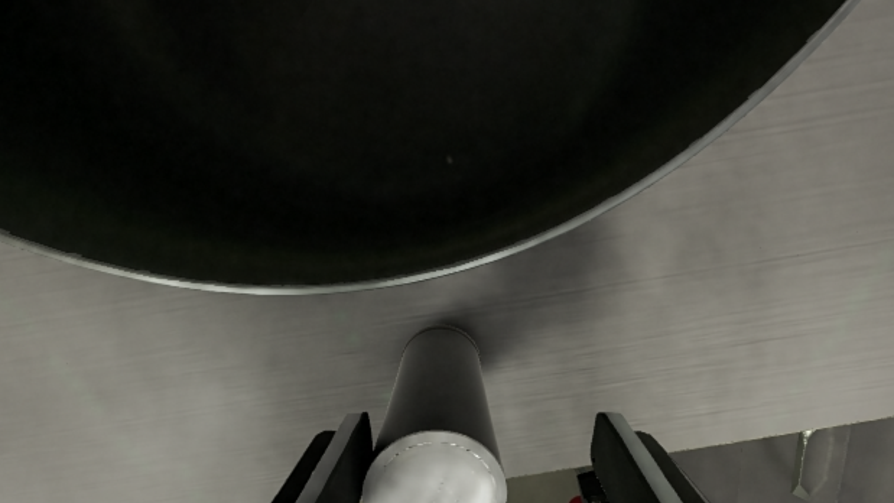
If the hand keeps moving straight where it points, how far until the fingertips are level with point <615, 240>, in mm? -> approximately 70mm
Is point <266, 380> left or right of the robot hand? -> left
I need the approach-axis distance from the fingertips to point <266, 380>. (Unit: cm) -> approximately 6.1cm
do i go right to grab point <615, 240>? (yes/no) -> yes
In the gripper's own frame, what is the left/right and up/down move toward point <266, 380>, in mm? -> left: 111mm / down: 21mm
